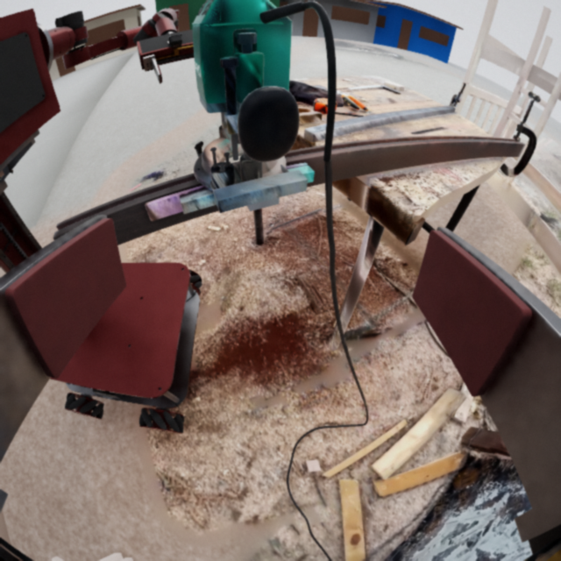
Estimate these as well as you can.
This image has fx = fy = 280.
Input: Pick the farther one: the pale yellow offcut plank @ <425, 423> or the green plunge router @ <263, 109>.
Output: the pale yellow offcut plank
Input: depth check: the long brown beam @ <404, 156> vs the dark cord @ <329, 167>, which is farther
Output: the long brown beam
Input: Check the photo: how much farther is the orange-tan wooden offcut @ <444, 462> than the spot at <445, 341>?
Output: 82.1 cm
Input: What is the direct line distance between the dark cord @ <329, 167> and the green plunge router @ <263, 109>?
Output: 11.5 cm
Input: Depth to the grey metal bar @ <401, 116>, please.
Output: 75.4 cm
